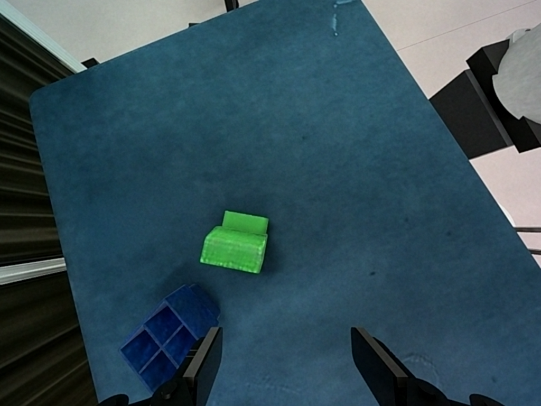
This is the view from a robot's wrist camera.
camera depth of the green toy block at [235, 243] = 165 millimeters
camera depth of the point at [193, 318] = 164 millimeters
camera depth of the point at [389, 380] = 71 millimeters
